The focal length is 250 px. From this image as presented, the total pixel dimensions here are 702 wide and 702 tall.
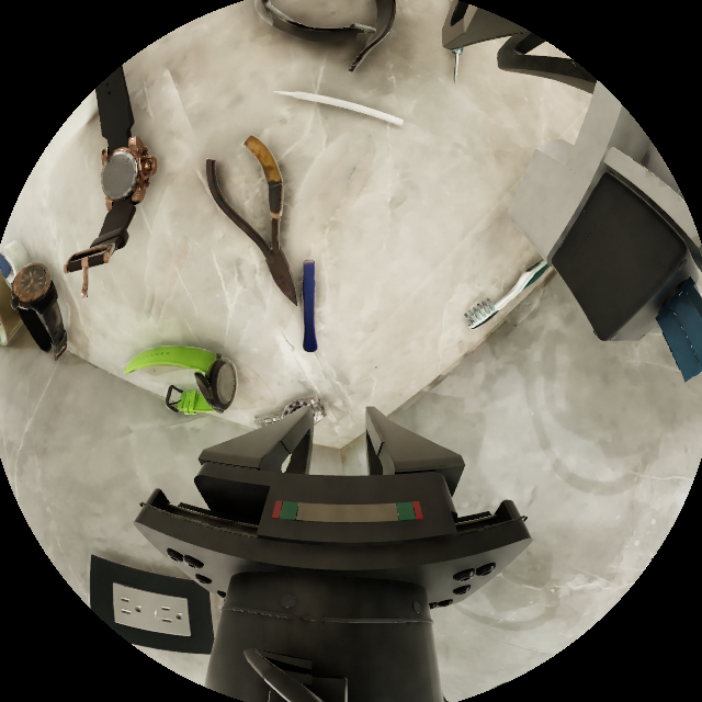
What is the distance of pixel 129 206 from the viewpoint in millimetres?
97

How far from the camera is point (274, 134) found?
10.4cm

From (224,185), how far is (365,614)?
19.5cm

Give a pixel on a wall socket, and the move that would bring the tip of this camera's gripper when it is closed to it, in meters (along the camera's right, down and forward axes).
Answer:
[202, 592], offset (-0.127, 0.181, -0.018)

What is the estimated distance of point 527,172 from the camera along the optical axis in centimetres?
4.3

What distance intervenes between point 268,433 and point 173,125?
0.184 meters

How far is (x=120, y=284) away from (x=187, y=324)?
7.4 cm

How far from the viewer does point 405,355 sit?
0.801 ft

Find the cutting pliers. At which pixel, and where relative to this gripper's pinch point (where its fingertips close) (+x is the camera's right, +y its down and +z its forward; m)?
[281,263], offset (-0.039, -0.094, 0.015)

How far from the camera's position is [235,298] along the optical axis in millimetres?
177

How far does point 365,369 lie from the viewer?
25.0 cm

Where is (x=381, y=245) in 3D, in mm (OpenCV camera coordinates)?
(21, -74, 164)

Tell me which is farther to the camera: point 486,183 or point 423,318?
point 423,318

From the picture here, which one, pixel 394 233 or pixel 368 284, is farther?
pixel 368 284

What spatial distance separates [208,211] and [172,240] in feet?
0.119

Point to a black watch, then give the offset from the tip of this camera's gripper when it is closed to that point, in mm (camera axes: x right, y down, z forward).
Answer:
(353, 66), offset (8, -185, -70)

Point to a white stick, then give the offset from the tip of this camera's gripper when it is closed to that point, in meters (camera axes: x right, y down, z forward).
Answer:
(306, 95), offset (-0.018, -0.177, -0.054)

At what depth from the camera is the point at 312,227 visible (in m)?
0.150

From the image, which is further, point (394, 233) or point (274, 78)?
point (394, 233)

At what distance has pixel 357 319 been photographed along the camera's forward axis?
0.678 ft

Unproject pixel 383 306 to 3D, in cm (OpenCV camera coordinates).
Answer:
(2.6, -3.6, 20.1)
